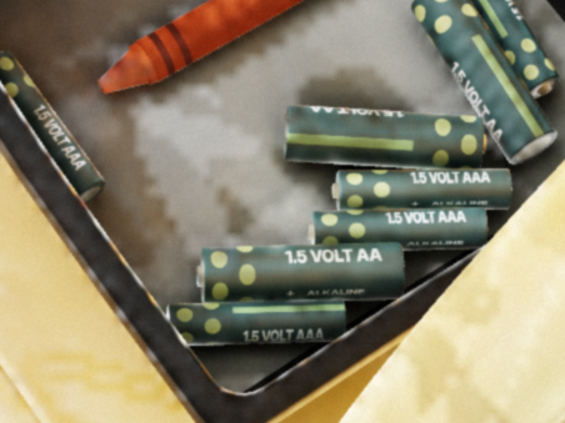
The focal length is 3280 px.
estimated depth of the small battery seen at (299, 325) - 31.5 inches
line length the small battery seen at (299, 325) to the large battery seen at (480, 80) - 3.2 inches
range to the large battery seen at (480, 80) - 32.6 inches
spatial distance point (556, 58) to point (126, 26) - 4.4 inches
depth reading for point (556, 58) - 33.3 inches
range to point (126, 26) - 33.0 inches
